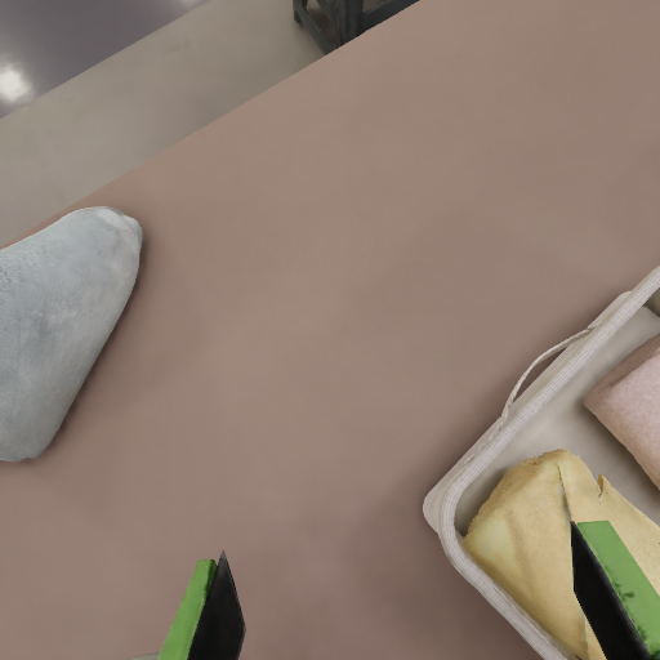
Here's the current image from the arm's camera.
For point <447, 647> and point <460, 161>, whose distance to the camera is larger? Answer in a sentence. In terms of distance to the camera, between point <447, 647> and point <460, 161> the larger belongs to point <460, 161>.
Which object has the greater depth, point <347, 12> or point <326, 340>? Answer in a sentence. In this photo, of point <347, 12> and point <326, 340>, the more distant one is point <347, 12>.
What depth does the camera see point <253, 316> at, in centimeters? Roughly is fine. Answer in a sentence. The distance from the camera to point <253, 316> is 41 centimetres.
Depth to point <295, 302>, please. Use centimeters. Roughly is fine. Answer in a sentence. In this image, the depth of point <295, 302> is roughly 41 centimetres.
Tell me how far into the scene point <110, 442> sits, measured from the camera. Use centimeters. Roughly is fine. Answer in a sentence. The z-distance from the camera to point <110, 442> is 40 centimetres.
